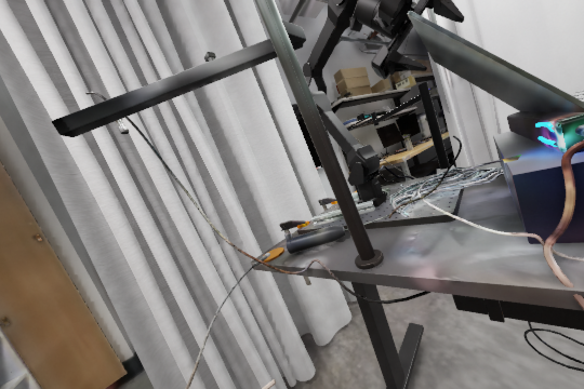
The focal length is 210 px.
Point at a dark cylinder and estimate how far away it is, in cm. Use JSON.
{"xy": [329, 238], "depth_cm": 49.0}
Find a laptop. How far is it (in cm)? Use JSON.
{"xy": [569, 124], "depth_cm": 22.7}
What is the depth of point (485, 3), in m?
1.40
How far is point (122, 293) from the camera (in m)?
0.78
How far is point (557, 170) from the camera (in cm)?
22.2
